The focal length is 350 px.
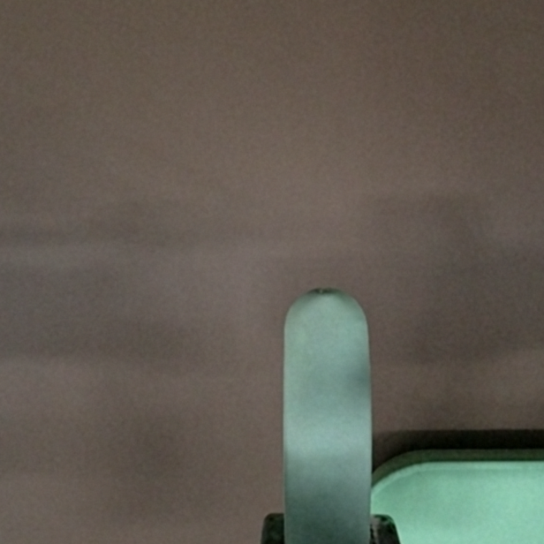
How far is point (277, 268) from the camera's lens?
0.473 feet

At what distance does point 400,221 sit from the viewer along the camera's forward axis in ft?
0.441

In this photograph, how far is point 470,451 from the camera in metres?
0.147

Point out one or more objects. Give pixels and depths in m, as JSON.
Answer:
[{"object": "light green spoon", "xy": [311, 368], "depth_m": 0.063}]

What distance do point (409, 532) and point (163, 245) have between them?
0.168 meters

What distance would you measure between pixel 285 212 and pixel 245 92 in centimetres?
4.8

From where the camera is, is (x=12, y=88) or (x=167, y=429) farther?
(x=167, y=429)

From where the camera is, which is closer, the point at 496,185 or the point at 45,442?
the point at 496,185

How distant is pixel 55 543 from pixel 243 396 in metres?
0.119

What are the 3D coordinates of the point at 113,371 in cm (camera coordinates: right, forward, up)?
(-6.6, 16.2, -4.2)

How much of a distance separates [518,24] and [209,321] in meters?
0.166

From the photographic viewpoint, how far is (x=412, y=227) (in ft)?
0.441

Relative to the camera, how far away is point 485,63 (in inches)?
4.64

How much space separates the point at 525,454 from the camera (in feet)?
0.464

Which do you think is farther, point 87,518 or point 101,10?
point 87,518

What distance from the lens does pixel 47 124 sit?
0.141 m

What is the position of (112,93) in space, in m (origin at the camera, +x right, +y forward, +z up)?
(-0.059, 0.135, 0.069)

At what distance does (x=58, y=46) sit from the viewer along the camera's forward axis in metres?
0.134
